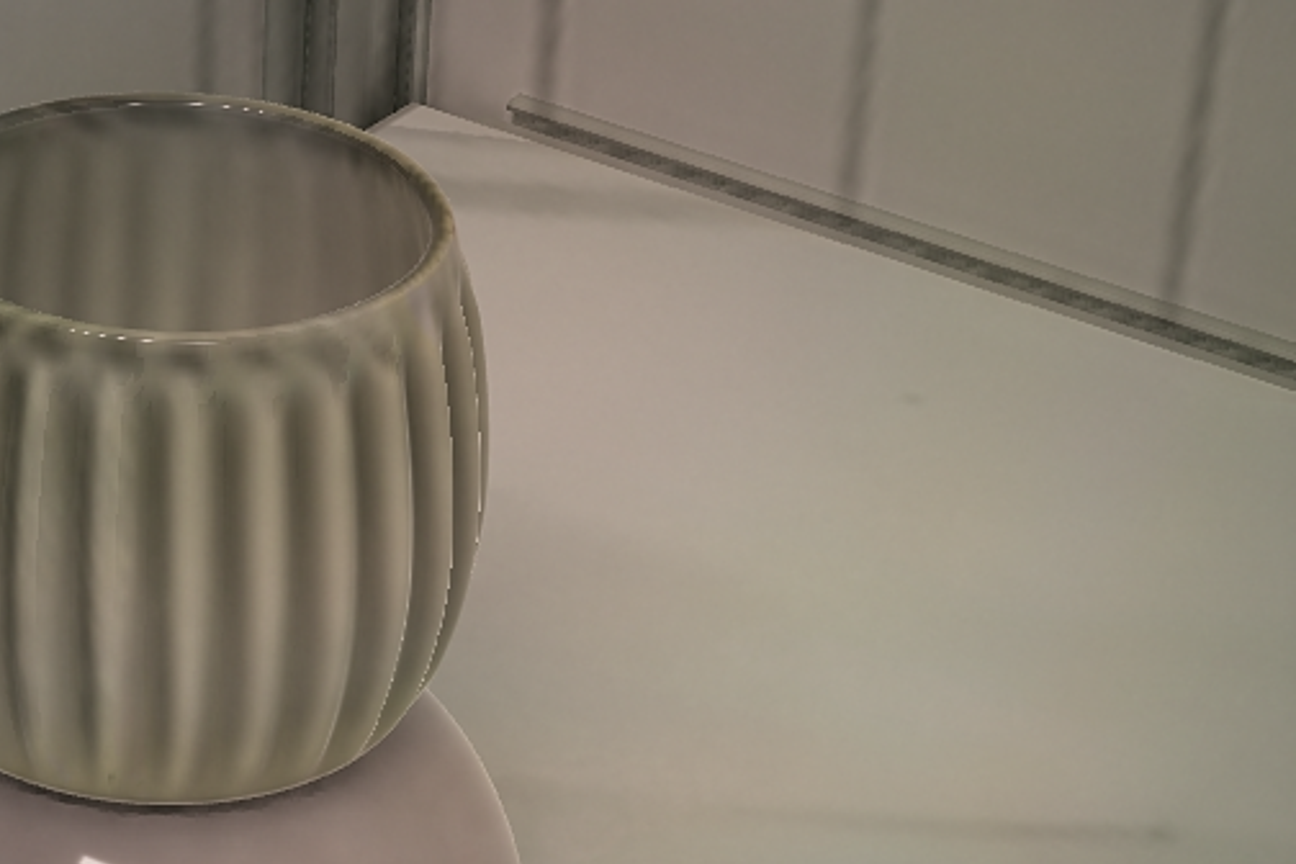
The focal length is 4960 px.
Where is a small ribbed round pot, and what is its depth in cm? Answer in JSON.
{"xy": [137, 520], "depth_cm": 69.2}
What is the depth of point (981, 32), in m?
1.034
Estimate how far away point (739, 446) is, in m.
0.949
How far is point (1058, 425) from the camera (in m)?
0.964
